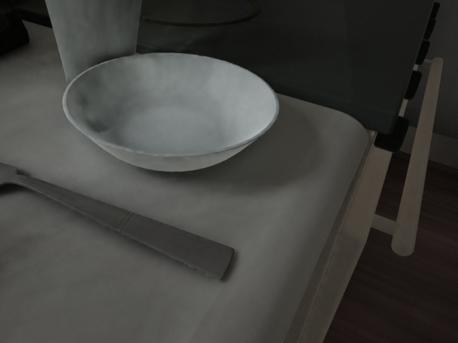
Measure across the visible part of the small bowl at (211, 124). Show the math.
True span ≈ 12.9 cm
Opposite edges: (64, 112), (279, 112)
Apparent span = 279 - 64 = 215 px
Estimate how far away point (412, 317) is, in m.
1.169
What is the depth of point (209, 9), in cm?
50.1
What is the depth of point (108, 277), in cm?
17.6
